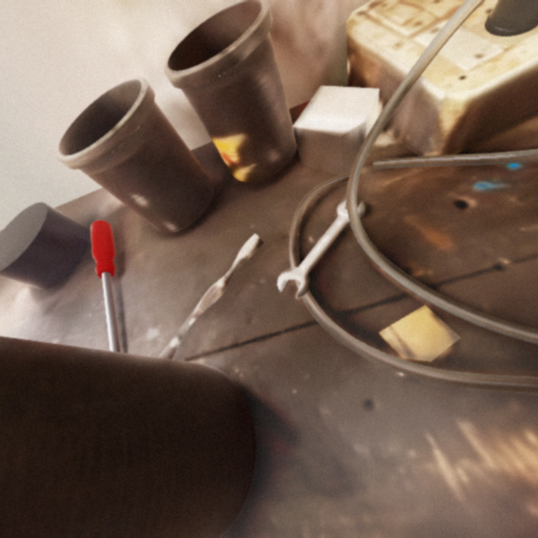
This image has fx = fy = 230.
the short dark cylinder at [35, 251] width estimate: 0.13 m.
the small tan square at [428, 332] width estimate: 0.04 m.
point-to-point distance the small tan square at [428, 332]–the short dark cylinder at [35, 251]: 0.43 m.
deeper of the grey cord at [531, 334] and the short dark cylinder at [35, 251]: The short dark cylinder.
